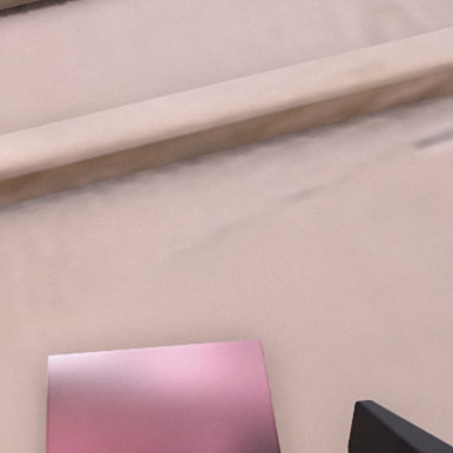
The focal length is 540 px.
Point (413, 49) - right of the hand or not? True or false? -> true
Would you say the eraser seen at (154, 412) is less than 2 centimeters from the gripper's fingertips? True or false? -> false
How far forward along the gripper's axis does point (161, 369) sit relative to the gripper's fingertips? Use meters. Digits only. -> 0.03
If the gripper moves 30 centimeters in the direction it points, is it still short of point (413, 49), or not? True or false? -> false
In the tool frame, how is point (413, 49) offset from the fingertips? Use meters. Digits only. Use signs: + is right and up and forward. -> (0.10, 0.06, 0.12)
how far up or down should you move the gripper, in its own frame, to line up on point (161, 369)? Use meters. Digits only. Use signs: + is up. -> -0.01
